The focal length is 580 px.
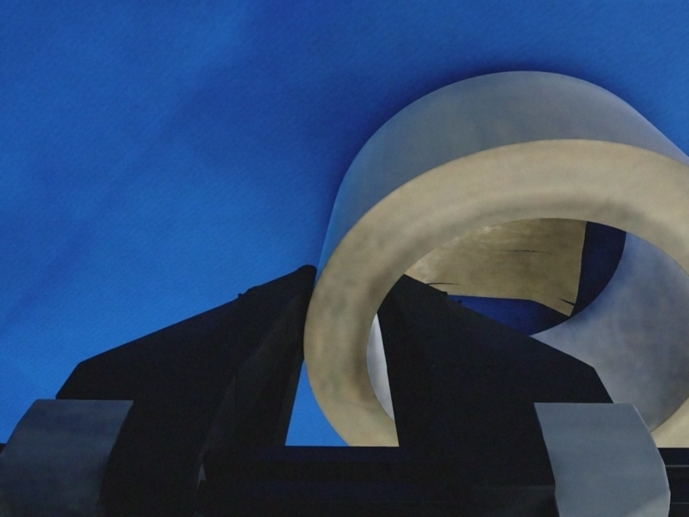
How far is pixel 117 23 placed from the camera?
0.173m

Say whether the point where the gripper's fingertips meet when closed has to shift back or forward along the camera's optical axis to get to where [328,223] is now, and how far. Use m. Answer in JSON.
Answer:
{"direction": "forward", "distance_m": 0.036}

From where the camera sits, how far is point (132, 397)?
0.272 ft

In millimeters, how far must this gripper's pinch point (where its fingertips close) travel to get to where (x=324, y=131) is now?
49

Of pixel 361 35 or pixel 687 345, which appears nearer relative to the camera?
pixel 687 345

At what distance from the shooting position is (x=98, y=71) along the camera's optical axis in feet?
0.597

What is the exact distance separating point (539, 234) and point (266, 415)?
0.357 feet

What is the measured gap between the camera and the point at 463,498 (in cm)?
7.3

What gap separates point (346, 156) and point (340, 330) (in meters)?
0.069

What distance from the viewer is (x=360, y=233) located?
12.2 centimetres

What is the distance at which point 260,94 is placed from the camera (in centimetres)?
17.8

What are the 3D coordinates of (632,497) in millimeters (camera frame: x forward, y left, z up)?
(71, -35, -29)

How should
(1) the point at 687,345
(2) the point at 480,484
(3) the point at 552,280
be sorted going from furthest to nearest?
(3) the point at 552,280 → (1) the point at 687,345 → (2) the point at 480,484

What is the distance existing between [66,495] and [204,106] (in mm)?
135

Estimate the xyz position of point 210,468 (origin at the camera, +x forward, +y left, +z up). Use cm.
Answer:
(8.8, 2.0, -3.2)

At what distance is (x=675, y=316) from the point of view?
0.146 meters

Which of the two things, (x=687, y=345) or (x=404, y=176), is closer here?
(x=404, y=176)

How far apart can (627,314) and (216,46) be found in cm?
14.5

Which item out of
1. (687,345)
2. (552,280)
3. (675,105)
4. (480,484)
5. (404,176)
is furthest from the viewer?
(552,280)

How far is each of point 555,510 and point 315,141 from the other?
13.6cm

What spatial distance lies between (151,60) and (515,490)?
0.160 metres

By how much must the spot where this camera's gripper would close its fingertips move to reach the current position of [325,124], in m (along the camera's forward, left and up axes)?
(0.018, 0.006, 0.047)

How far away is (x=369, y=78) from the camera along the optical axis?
0.171m

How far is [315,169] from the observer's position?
7.44 inches

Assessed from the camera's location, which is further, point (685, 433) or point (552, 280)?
point (552, 280)

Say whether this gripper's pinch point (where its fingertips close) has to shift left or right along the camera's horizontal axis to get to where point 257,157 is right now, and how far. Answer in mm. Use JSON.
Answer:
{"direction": "left", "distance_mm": 29}

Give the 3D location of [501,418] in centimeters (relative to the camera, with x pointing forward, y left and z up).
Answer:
(7.9, -2.2, -2.2)
